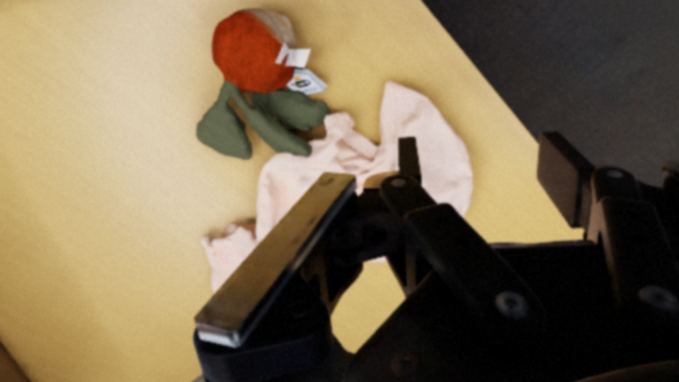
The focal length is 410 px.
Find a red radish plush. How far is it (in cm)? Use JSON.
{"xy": [269, 50], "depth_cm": 36.4}
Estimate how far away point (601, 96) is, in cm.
130.1
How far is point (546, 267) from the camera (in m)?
0.089
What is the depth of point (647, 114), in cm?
133.9
